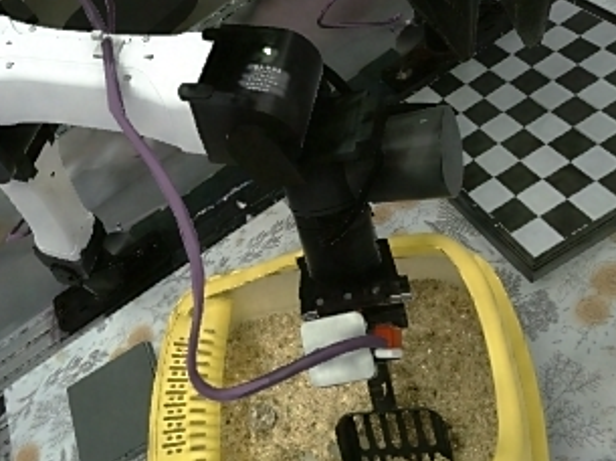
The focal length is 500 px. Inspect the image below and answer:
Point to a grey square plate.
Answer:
[106,391]

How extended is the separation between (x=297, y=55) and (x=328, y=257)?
142 mm

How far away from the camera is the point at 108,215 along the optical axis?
821 millimetres

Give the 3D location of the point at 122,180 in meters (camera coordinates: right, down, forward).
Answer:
(-0.334, -0.088, 0.855)

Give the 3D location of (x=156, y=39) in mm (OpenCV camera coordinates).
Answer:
(-98, -121, 311)

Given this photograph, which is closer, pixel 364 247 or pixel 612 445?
pixel 364 247

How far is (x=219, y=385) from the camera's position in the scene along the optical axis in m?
0.518

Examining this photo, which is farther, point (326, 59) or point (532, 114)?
point (326, 59)

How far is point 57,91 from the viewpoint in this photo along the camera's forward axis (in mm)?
310

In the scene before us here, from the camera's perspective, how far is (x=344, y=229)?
1.093 ft

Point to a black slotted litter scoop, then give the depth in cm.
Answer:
(382, 405), 47.2 cm

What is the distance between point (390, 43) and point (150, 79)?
2.046 feet

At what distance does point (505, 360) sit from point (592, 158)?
32.2 centimetres

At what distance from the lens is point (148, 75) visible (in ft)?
0.961

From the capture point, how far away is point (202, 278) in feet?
0.743

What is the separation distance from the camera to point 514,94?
683 millimetres

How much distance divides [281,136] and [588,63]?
1.789 feet

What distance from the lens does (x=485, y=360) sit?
1.642ft

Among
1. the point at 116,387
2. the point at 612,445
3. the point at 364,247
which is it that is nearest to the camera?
the point at 364,247
